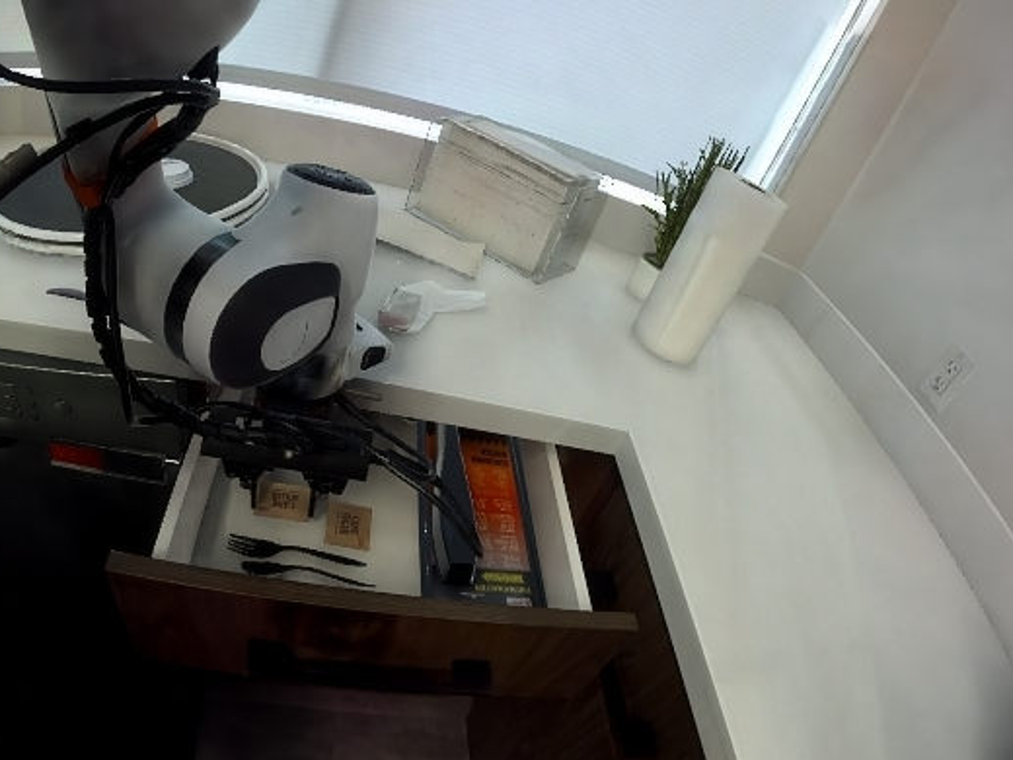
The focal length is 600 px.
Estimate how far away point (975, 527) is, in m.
0.775
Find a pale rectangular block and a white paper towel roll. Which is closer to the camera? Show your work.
Pale rectangular block: pixel (550, 154), depth ≈ 84.3 cm
White paper towel roll: pixel (743, 221), depth ≈ 70.5 cm
Compare the depths: 70.5 < 84.3
Answer: white paper towel roll
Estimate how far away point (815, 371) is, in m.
1.103
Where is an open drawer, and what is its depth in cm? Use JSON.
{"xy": [246, 622], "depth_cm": 43.6}
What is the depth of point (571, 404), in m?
0.678
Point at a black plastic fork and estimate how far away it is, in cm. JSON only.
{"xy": [265, 546], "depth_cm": 56.0}
